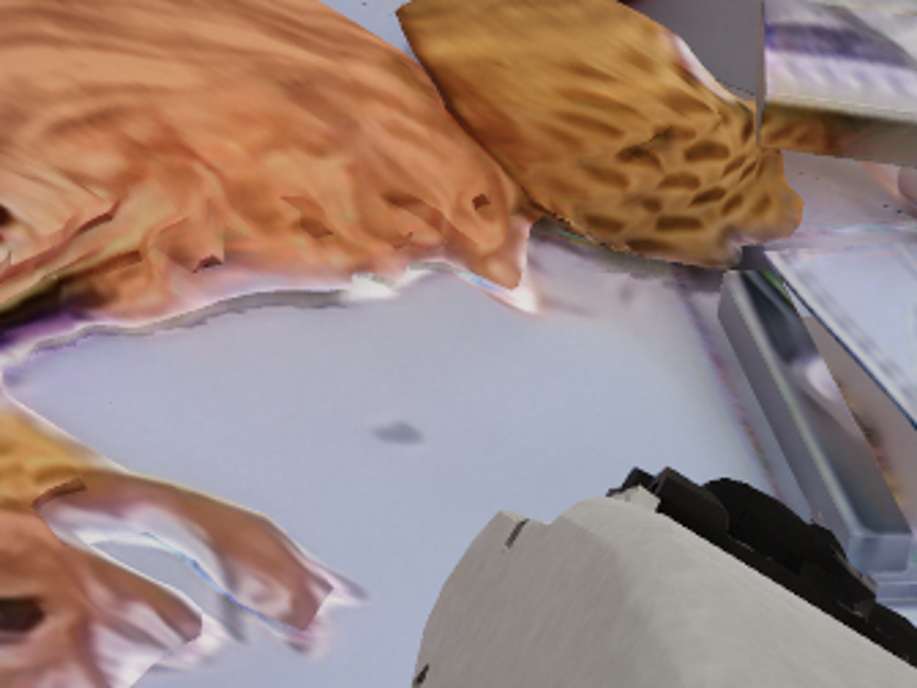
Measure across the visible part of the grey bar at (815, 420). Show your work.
Real size ≈ 2.7 cm
Opposite edges: (777, 440), (845, 405)
Apparent size = √((845 - 777)² + (440 - 405)²) = 76 px
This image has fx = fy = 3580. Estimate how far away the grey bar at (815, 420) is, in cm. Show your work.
Distance = focal length × real size / apparent size = 3580 × 2.7 / 76 = 127.2 cm
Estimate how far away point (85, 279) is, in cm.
126.6
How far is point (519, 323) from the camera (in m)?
1.31
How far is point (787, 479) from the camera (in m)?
1.24
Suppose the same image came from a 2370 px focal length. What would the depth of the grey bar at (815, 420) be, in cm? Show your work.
Distance = focal length × real size / apparent size = 2370 × 2.7 / 76 = 84.2 cm
